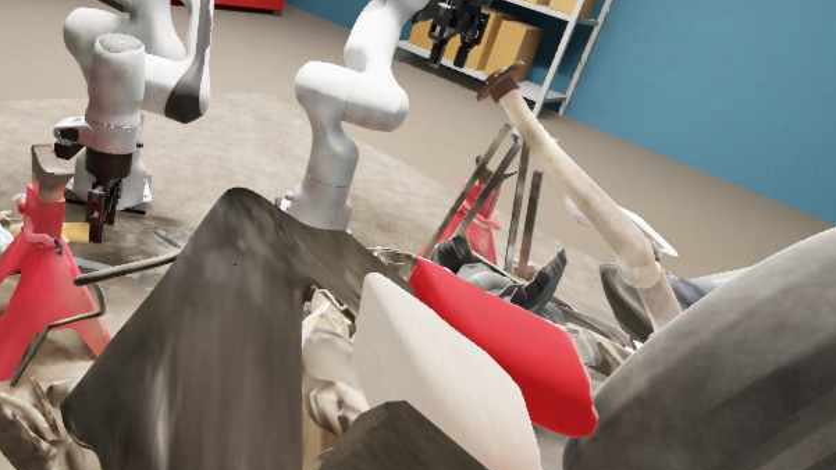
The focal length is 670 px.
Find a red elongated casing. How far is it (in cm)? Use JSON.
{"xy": [486, 321], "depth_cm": 51.0}
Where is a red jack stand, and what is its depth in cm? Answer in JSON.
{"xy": [52, 298], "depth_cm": 96.4}
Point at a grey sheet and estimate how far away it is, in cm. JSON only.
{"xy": [162, 387], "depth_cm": 74.3}
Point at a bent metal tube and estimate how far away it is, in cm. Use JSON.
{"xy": [150, 264], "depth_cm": 79.3}
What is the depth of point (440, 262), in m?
1.06
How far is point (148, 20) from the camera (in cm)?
128.1
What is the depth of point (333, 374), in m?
0.75
